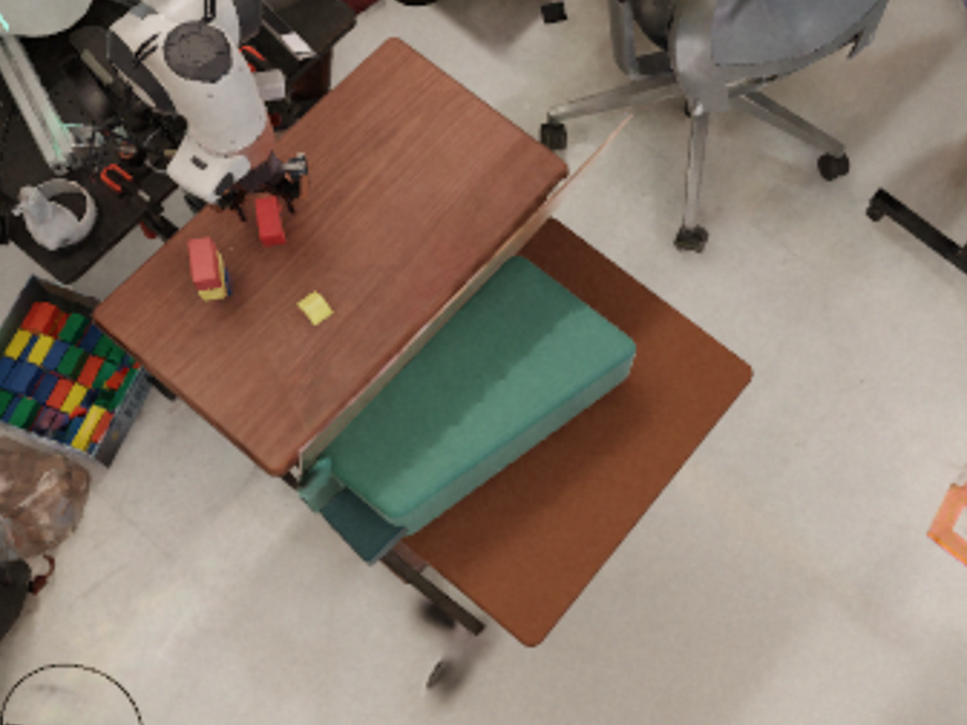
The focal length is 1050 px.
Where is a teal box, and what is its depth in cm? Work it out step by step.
Position in the image: (421, 470)
Edges: (344, 540), (582, 302)
Apparent span = √((582 − 344)² + (540 − 302)²) = 337 px
Actual span ≈ 44.6 cm
Depth = focal length × actual span / apparent span = 1050 × 44.6 / 337 = 139.0 cm
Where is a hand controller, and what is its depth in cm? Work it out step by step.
Position in the image: (38, 220)
Edges: (26, 222), (94, 202)
Apparent span = √((94 − 26)² + (222 − 202)²) = 71 px
Actual span ≈ 9.6 cm
Depth = focal length × actual span / apparent span = 1050 × 9.6 / 71 = 142.0 cm
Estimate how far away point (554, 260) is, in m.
1.62
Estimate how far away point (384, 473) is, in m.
1.33
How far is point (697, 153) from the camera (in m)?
2.25
